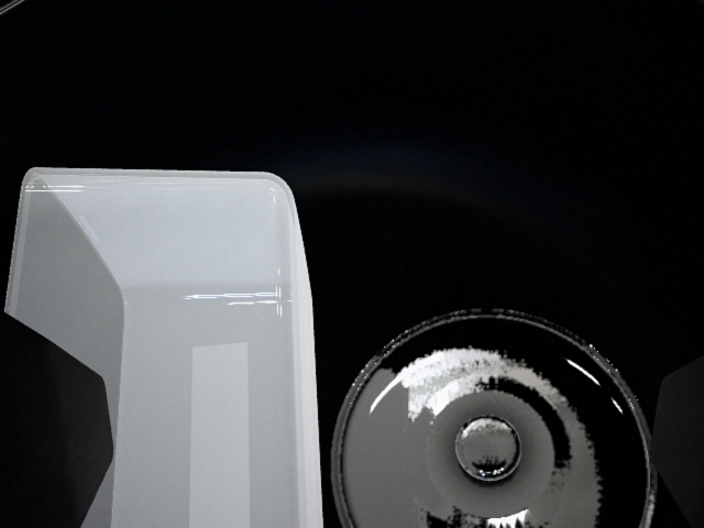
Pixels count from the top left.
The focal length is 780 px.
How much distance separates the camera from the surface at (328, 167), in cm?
27.1 centimeters.

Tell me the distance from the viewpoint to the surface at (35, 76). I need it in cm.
20.7 centimeters.

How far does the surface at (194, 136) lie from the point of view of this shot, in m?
0.256 meters.

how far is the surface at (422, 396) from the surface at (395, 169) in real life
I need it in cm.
8.1 centimeters.

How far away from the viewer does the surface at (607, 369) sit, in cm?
23.3 centimeters.

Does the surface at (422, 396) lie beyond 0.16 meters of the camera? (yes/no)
Yes.

